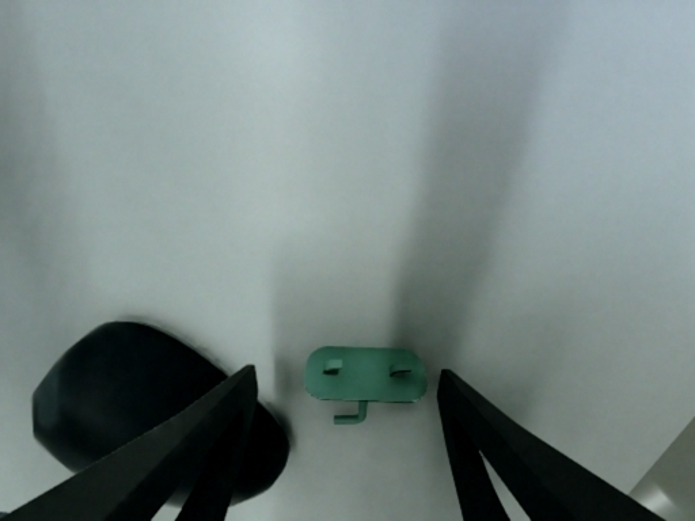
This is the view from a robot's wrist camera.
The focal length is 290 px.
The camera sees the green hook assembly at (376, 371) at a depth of 11.2 cm.
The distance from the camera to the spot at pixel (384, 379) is 11.0 cm.
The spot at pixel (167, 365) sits 10.9 cm from the camera.
